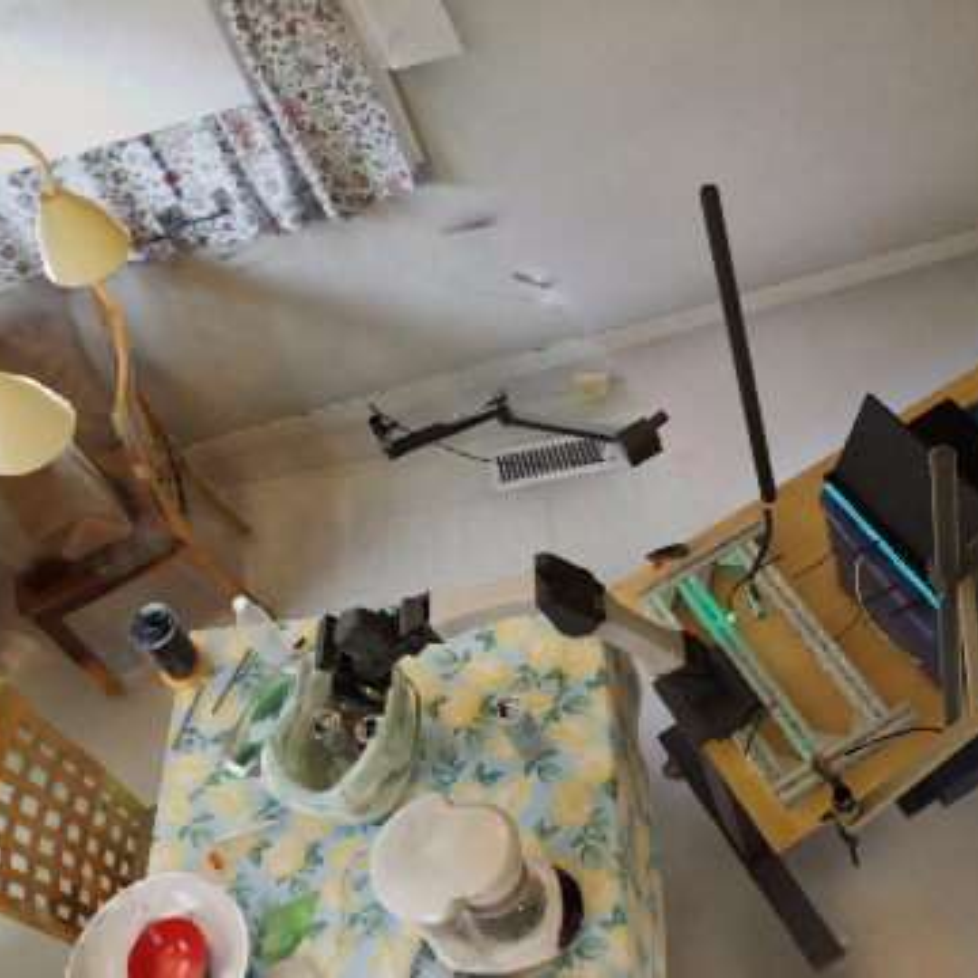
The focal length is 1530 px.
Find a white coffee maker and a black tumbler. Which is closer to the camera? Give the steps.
White coffee maker: pixel (430, 832), depth ≈ 236.1 cm
Black tumbler: pixel (194, 658), depth ≈ 295.9 cm
Compare the depths: 236.1 < 295.9
Closer to the camera: white coffee maker
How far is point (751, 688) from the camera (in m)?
2.64
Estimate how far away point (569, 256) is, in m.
4.00
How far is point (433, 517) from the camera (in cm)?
406.9
